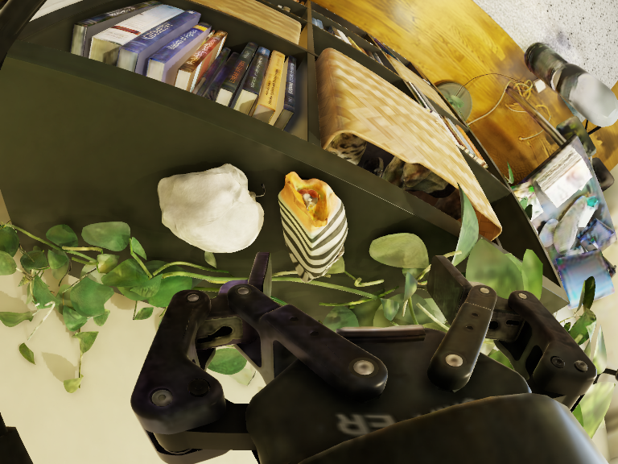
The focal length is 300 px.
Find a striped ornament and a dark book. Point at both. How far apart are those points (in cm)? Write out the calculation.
Striped ornament: pixel (327, 227), depth ≈ 25.9 cm
Dark book: pixel (247, 92), depth ≈ 35.1 cm
Gap in the image plane ≈ 19.6 cm
Depth gap = 35.1 − 25.9 = 9.2 cm
Total distance = √(gap in the image plane² + depth gap²) = √(19.6² + 9.2²) = 21.7 cm
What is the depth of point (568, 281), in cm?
137.2
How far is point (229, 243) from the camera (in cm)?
26.2
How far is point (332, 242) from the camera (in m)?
0.271
